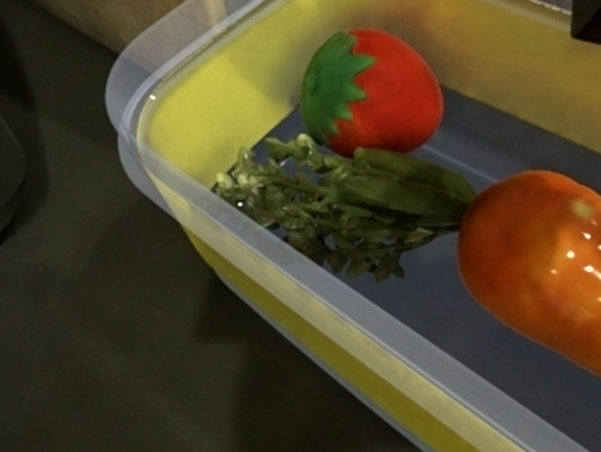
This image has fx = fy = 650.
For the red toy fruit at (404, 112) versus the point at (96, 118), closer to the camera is the red toy fruit at (404, 112).
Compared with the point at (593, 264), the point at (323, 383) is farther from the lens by 43 mm.
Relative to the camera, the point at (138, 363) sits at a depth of 198 mm.
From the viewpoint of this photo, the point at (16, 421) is 193 mm away.
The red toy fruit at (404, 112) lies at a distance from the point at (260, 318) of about 76 mm.
